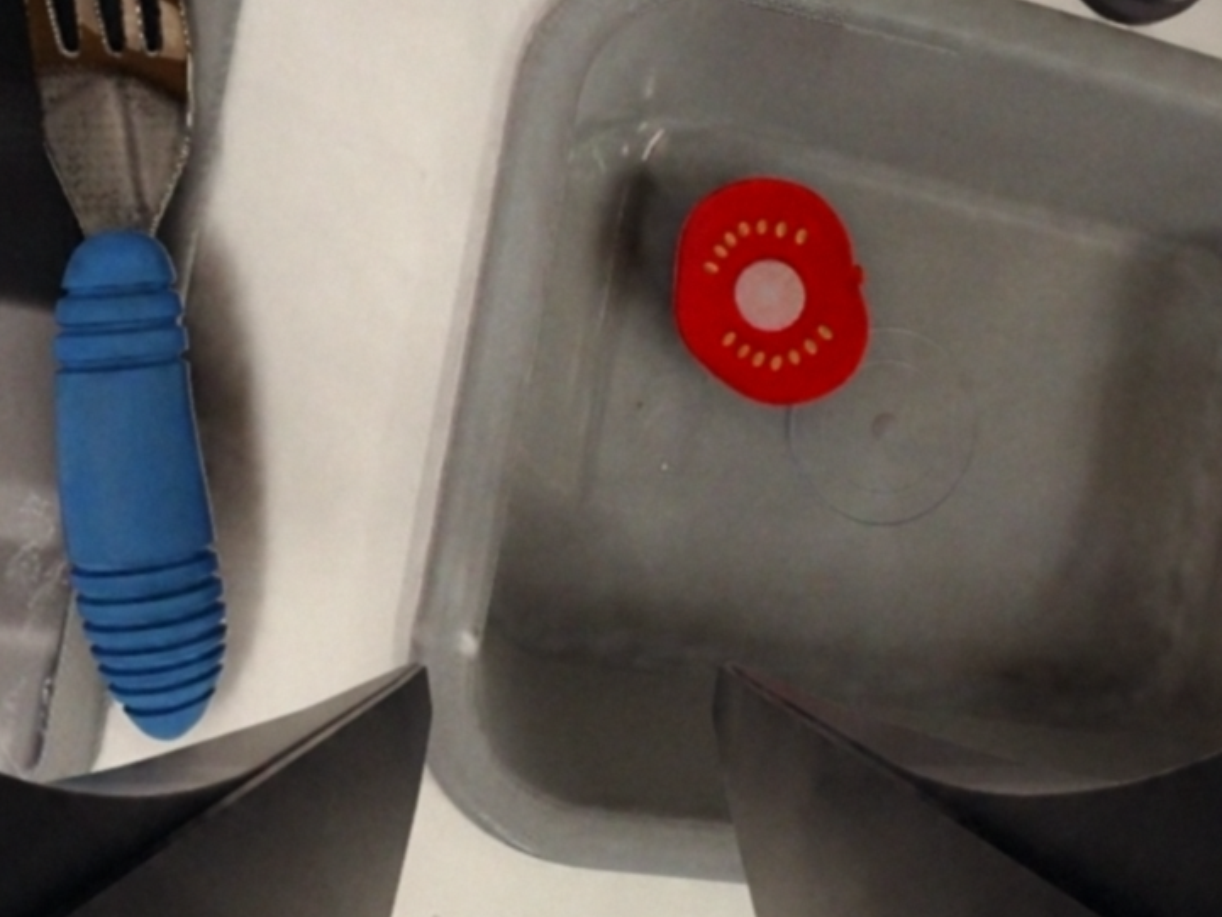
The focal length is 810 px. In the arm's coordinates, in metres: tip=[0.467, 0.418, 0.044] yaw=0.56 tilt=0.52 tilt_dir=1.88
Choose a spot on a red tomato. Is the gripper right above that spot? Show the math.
Red tomato: at (731, 288)
Where the gripper would land: (518, 543)
Error right in the picture ~ 0.049 m
Error up in the picture ~ 0.067 m
Picture right, in the arm's axes = (cos(yaw), sin(yaw)) = (cos(0.56), sin(0.56)) = (0.847, 0.531)
Picture up, in the arm's axes = (-sin(yaw), cos(yaw)) = (-0.531, 0.847)
Move = error right * picture right + error up * picture up = 0.049 * (0.847, 0.531) + 0.067 * (-0.531, 0.847) = (0.006, 0.083) m
Target = tip + move = (0.467, 0.418) + (0.006, 0.083) = (0.473, 0.501) m
Distance to move = sqrt(0.006**2 + 0.083**2) = 0.083 m
Lined up (within 0.02 m)? 0.083 >= 0.02, so no
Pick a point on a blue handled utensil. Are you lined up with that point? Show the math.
Blue handled utensil: at (160, 653)
Where the gripper would land: (518, 543)
Error right in the picture ~ -0.066 m
Error up in the picture ~ 0.002 m
Picture right, in the arm's axes = (cos(yaw), sin(yaw)) = (cos(0.56), sin(0.56)) = (0.847, 0.531)
Picture up, in the arm's axes = (-sin(yaw), cos(yaw)) = (-0.531, 0.847)
Move = error right * picture right + error up * picture up = -0.066 * (0.847, 0.531) + 0.002 * (-0.531, 0.847) = (-0.057, -0.033) m
Target = tip + move = (0.467, 0.418) + (-0.057, -0.033) = (0.410, 0.385) m
Distance to move = sqrt((-0.057)**2 + (-0.033)**2) = 0.066 m
Lined up (within 0.02 m)? 0.066 >= 0.02, so no
